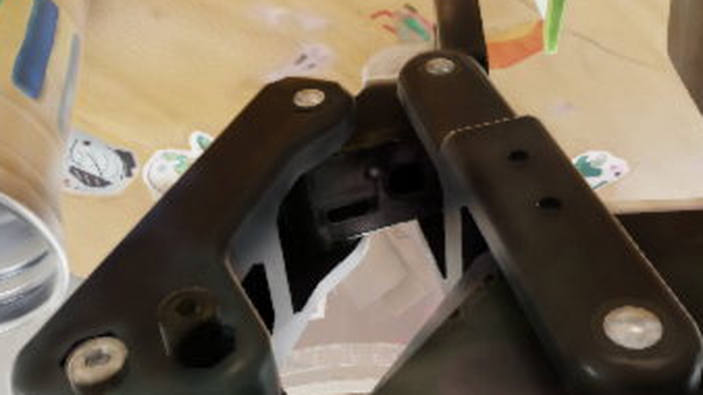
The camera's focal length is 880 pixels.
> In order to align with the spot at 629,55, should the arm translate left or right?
Pretty sure it's right.
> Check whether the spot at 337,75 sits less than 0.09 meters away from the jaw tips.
no
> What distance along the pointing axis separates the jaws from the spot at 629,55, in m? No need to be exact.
It's 0.18 meters.
